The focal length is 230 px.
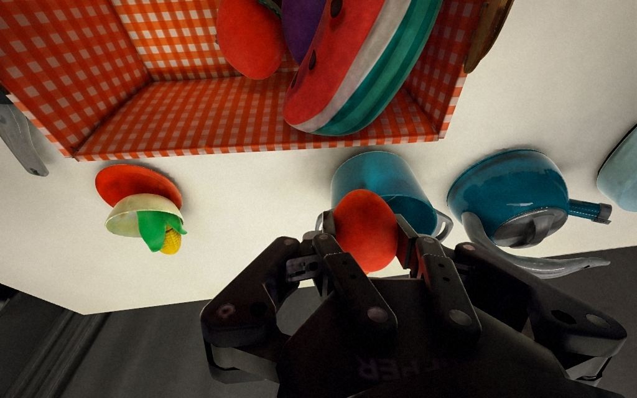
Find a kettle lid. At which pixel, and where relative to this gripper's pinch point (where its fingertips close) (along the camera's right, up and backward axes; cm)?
[530,231], offset (21.1, -1.8, -9.4)

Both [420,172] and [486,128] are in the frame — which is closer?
[486,128]

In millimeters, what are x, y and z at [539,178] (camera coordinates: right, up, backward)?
(239, 22, -253)

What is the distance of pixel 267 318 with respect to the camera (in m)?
0.075

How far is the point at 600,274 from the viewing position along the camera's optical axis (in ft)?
2.439

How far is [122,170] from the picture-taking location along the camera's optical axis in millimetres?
282

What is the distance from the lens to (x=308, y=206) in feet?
1.137

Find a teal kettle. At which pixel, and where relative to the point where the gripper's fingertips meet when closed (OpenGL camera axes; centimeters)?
[482,208], offset (16.4, 0.7, -10.5)

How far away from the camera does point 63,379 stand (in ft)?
3.890

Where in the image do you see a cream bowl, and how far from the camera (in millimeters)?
[127, 209], 266 millimeters

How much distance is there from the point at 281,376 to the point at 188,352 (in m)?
1.275

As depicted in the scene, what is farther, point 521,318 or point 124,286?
point 124,286

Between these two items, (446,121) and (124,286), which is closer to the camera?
(446,121)

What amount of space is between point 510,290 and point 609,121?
31.3 cm

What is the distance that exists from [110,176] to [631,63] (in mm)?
560

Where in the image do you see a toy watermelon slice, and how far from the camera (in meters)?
[377,38], 0.098 meters

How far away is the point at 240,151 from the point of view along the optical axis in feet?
0.528

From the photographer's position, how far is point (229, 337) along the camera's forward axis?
73 millimetres

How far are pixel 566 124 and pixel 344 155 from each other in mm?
246

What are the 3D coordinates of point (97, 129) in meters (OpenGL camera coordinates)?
(-0.164, 0.051, -0.174)

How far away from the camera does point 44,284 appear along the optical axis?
507mm
